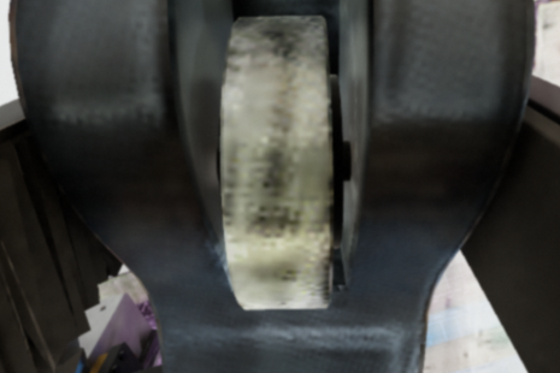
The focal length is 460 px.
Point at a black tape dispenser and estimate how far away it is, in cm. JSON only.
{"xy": [218, 54], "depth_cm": 6.7}
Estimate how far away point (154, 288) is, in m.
0.077
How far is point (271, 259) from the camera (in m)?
0.049
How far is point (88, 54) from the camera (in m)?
0.045
